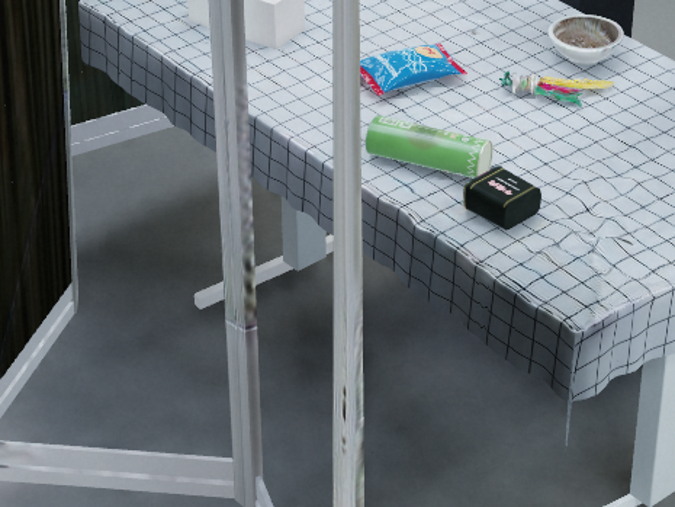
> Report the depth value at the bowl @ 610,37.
11.8 ft
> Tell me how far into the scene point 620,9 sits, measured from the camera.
13.1 ft
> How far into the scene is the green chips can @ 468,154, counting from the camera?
10.6 ft
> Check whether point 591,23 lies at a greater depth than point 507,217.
yes
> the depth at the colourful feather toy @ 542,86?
11.4 ft
